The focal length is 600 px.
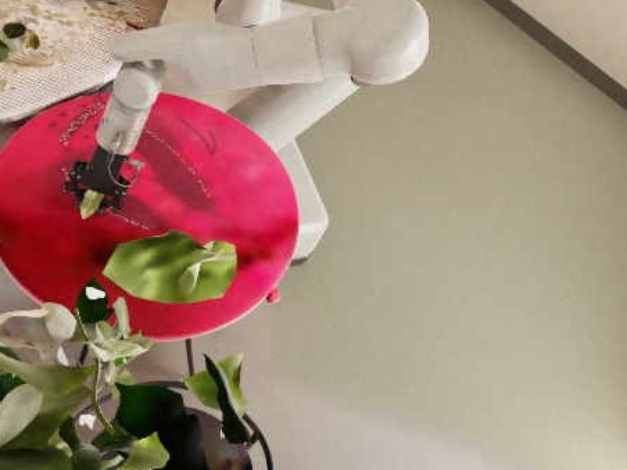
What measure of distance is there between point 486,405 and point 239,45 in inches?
64.75

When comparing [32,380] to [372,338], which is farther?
[372,338]

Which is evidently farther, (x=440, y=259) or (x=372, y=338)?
(x=440, y=259)

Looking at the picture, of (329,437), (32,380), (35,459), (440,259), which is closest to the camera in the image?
(32,380)

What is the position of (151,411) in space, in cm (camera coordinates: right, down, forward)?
(-14.4, 15.8, 54.2)

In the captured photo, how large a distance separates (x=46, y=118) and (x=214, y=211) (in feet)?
1.110

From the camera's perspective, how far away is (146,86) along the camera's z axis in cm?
80.2

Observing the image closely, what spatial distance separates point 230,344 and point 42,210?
960mm

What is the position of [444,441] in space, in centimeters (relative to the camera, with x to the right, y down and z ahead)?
(42.0, 66.1, 190.0)

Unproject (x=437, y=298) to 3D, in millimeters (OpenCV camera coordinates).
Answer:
(463, 238, 2212)

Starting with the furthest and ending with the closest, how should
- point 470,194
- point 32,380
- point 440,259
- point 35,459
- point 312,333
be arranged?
point 470,194, point 440,259, point 312,333, point 35,459, point 32,380

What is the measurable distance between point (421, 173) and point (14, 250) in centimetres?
188.9

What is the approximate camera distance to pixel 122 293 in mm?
951

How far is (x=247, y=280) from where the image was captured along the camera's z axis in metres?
1.037

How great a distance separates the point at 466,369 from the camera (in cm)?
208.0

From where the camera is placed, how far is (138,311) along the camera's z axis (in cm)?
94.3

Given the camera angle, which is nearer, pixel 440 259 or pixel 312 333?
pixel 312 333

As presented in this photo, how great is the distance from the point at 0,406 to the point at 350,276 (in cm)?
179.7

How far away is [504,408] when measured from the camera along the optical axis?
2.042 m

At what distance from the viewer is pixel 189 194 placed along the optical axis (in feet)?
3.596

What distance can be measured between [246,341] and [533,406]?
41.15 inches

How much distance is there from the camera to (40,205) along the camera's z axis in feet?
3.242

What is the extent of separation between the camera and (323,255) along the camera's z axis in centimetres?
214.9
